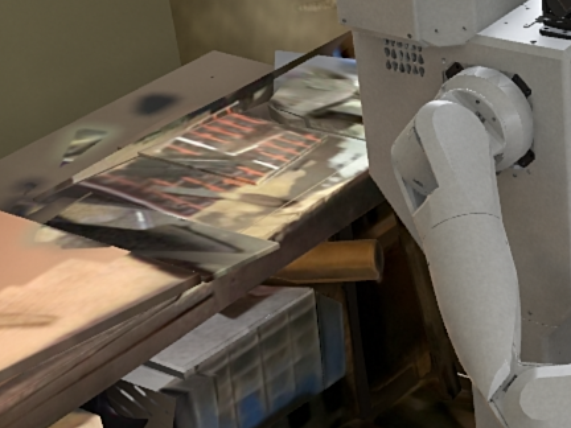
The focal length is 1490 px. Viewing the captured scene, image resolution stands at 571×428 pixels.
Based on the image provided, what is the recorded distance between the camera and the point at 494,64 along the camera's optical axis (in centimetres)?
213.9

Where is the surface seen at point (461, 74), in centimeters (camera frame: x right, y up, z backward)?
(25.5, 20.2, -215.5)

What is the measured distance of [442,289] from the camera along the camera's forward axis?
1977 mm

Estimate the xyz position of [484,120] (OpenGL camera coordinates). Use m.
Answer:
(0.285, 0.135, -2.137)

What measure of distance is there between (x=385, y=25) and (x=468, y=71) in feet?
0.46

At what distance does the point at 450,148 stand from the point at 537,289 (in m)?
0.36

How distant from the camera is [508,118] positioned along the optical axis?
83.23 inches

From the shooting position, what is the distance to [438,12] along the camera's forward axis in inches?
84.11

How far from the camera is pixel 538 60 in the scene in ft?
6.84

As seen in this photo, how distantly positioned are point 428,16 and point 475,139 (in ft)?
0.66

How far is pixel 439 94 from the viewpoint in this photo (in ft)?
7.09

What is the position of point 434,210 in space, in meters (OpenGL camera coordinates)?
(0.201, 0.005, -2.014)

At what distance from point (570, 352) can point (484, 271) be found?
20.24 inches

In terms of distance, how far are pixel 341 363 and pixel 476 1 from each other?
1.63 metres

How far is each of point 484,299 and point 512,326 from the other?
0.168 ft

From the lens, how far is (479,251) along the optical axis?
196.6 cm

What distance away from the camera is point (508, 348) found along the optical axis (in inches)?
75.18

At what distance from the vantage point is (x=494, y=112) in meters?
2.11
